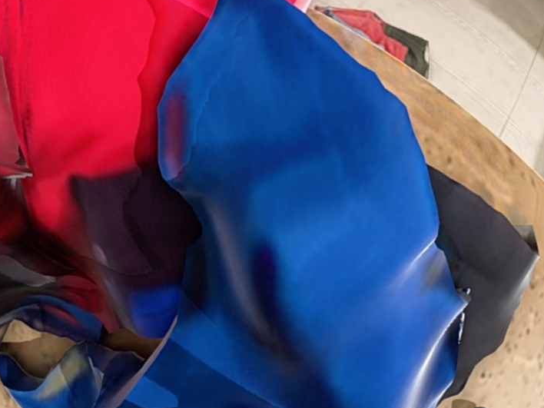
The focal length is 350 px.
Input: I'm trying to tell which is farther from the camera, the spot at pixel (416, 209) or the spot at pixel (485, 44).
A: the spot at pixel (485, 44) B: the spot at pixel (416, 209)
Output: A: the spot at pixel (485, 44)
Input: the spot at pixel (45, 393) vs the spot at pixel (99, 147), which is further away
A: the spot at pixel (99, 147) B: the spot at pixel (45, 393)
Output: B: the spot at pixel (45, 393)
Input: So how far away from us is the spot at pixel (138, 237) in this picture?
A: 4.7 centimetres B: 2.7 centimetres C: 8.0 centimetres
Output: C: 8.0 centimetres
Input: Please report the distance between the lens and the spot at pixel (108, 354).
A: 16.3 centimetres B: 6.4 centimetres C: 4.0 centimetres D: 10.2 centimetres
Output: D: 10.2 centimetres
Input: In this picture, how far from the camera is the spot at pixel (469, 10)?
A: 52.8 centimetres B: 26.5 centimetres C: 105.3 centimetres D: 210.1 centimetres
Output: C: 105.3 centimetres
Input: What distance is there between the spot at pixel (485, 44) and the spot at pixel (45, 393)?
A: 1355.4 centimetres B: 302.4 centimetres C: 640.2 centimetres D: 142.8 centimetres
Output: D: 142.8 centimetres
